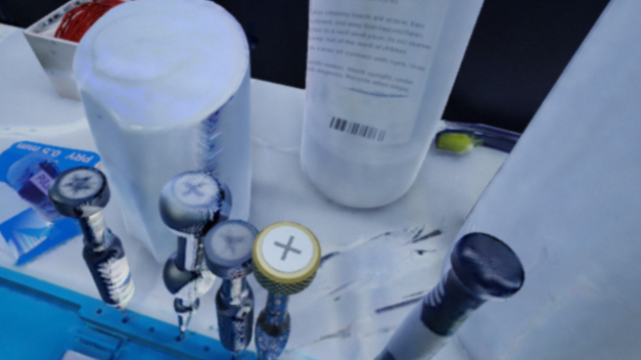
<question>Which is farther out, the blue card at (39, 235) or the screwdriver at (291, 253)?</question>
<answer>the blue card</answer>
<question>How far does the camera sit from the translucent white bottle at (371, 82)?</question>
<answer>186 millimeters</answer>
<question>For the point at (455, 223) and the point at (218, 24), whose distance to the camera is larger?</question>
<answer>the point at (455, 223)</answer>
<question>Check: the point at (517, 225) nearer than 330 millimeters to camera? True or false?</question>
<answer>true</answer>
<question>Given 430 millimeters, is the point at (388, 142) nearer the camera than that? True or false?</question>
<answer>true</answer>
